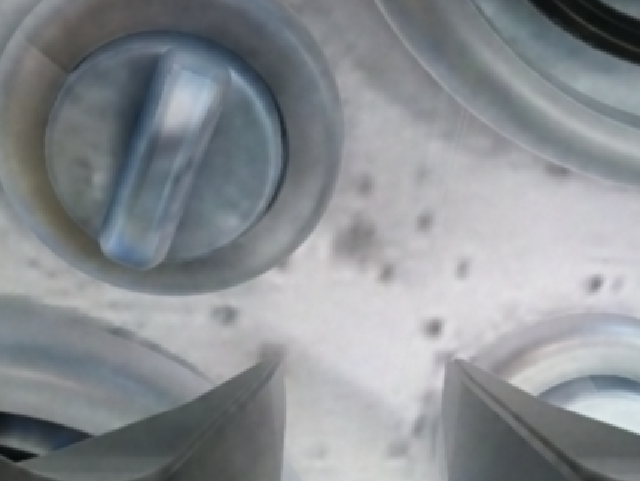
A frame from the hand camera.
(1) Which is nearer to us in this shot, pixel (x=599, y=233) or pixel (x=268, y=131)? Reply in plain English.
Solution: Pixel (x=268, y=131), by the look of it.
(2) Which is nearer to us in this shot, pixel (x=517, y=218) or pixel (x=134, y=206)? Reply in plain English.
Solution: Pixel (x=134, y=206), by the look of it.
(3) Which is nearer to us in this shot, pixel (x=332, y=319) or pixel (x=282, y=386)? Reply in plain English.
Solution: Pixel (x=282, y=386), by the look of it.
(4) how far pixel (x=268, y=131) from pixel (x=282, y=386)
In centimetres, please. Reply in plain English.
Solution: That's roughly 3.7 centimetres.
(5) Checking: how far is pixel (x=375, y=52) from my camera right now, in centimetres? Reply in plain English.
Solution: About 13.1 centimetres from the camera.
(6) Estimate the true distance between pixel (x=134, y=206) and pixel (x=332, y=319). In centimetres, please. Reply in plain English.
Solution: Roughly 4.7 centimetres in a straight line.
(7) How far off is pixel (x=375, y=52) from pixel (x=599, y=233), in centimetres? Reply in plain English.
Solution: Best guess: 5.1 centimetres.
